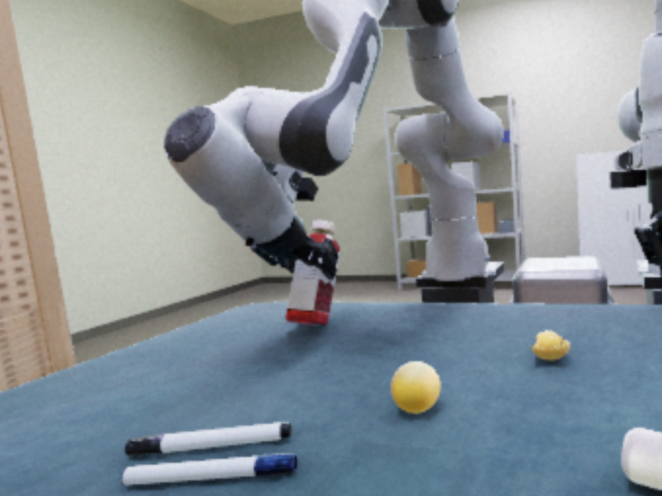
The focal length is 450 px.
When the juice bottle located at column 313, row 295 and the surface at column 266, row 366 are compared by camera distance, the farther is the juice bottle located at column 313, row 295.
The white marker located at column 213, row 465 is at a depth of 0.400 m.
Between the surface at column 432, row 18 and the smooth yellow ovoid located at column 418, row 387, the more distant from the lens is the surface at column 432, row 18.
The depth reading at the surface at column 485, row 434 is 0.383 m.
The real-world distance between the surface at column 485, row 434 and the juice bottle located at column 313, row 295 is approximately 0.437 m.
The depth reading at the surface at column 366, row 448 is 0.402 m.
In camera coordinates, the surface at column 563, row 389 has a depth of 0.434 m.
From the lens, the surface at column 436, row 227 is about 1.024 m away.
